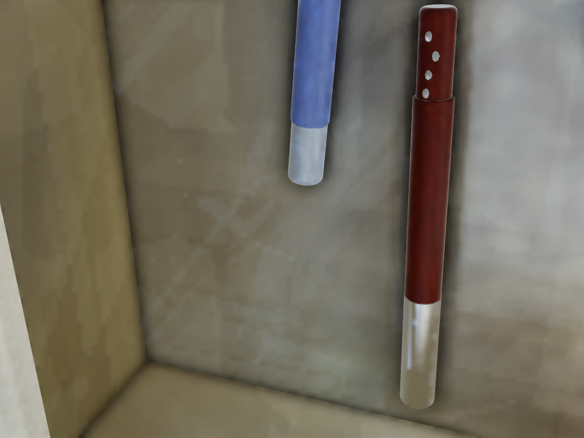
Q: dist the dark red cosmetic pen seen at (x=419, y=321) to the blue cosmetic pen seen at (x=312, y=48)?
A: 9.0cm
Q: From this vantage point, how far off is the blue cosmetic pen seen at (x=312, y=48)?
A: 18.3cm
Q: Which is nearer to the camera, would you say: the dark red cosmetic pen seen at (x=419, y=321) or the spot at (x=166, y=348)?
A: the dark red cosmetic pen seen at (x=419, y=321)
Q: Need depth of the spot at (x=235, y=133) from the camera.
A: 21.6cm
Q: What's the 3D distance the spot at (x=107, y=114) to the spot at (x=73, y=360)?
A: 8.4cm
